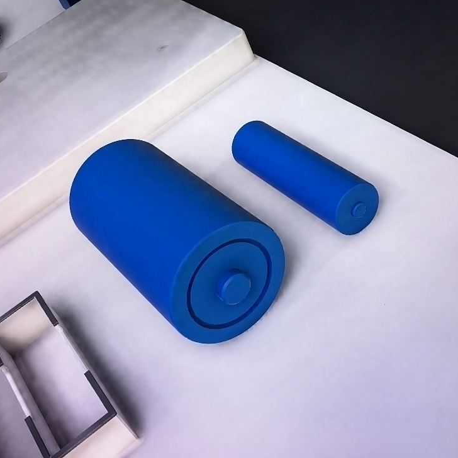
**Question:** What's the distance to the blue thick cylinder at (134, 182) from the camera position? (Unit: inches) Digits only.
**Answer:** 8

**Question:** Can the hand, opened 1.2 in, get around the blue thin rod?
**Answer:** Yes.

